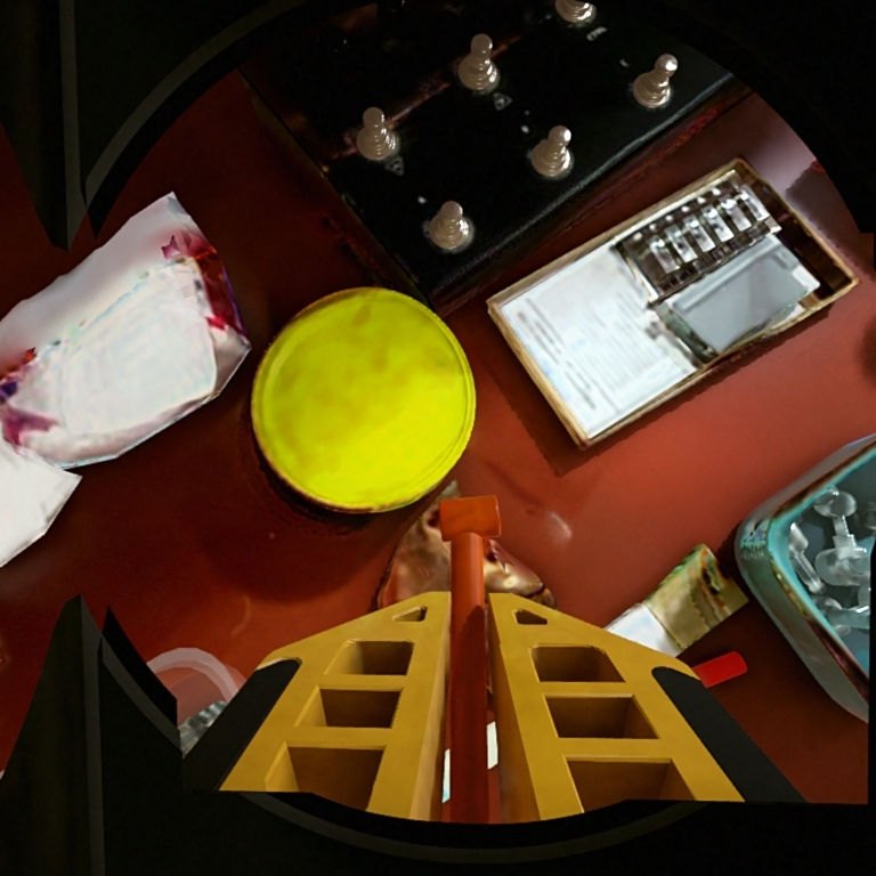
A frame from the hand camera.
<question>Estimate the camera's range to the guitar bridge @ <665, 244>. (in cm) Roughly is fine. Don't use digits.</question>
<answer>twenty-five centimetres</answer>
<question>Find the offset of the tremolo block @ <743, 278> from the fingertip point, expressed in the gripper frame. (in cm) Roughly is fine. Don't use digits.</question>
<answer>thirteen centimetres right; four centimetres up; eighteen centimetres forward</answer>
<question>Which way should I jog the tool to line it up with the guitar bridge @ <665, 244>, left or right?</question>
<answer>right</answer>
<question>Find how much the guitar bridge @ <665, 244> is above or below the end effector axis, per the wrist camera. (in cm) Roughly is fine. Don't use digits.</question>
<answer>five centimetres up</answer>
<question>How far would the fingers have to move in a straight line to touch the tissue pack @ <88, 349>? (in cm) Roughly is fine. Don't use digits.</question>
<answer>twenty-one centimetres</answer>
